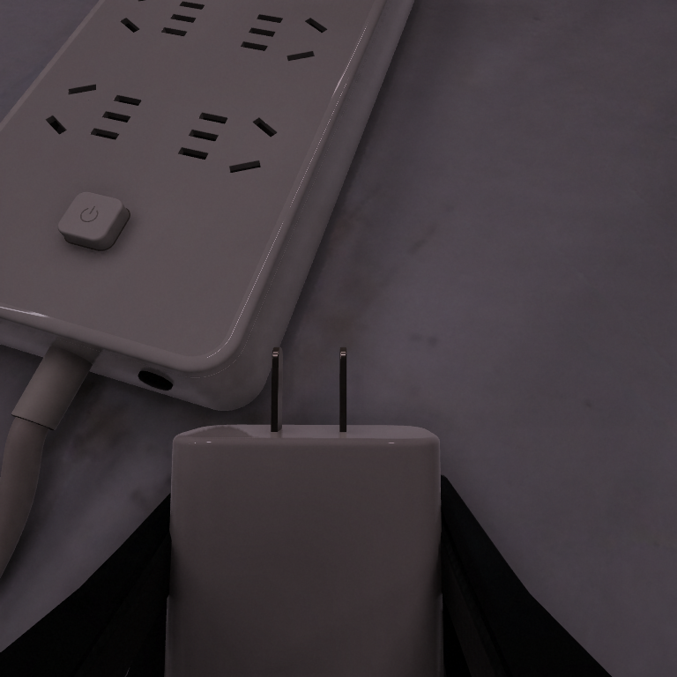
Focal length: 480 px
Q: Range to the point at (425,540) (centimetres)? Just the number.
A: 7.8
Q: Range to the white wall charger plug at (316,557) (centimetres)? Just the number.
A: 7.7
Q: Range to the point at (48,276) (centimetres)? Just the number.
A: 10.7
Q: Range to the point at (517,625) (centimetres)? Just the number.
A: 6.3
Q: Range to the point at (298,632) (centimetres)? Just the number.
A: 7.6
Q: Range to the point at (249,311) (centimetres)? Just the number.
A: 10.2
